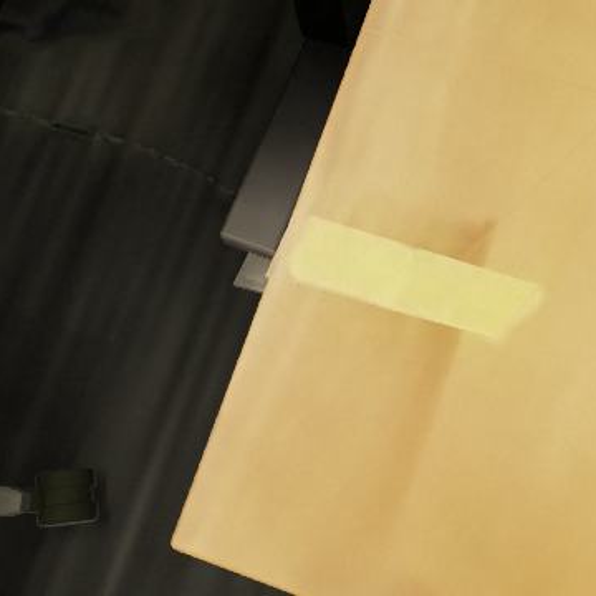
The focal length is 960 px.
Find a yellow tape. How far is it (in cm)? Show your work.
Location: (446, 282)
Edges: (280, 243), (511, 312)
Size in the image = sqrt((511 - 280)**2 + (312 - 243)**2) = 241 px
Physical size ~ 8.6 cm
Depth = focal length * physical size / size in the image = 960 * 8.6 / 241 = 34.3 cm
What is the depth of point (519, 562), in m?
0.314
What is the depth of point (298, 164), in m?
1.030
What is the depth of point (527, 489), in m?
0.320
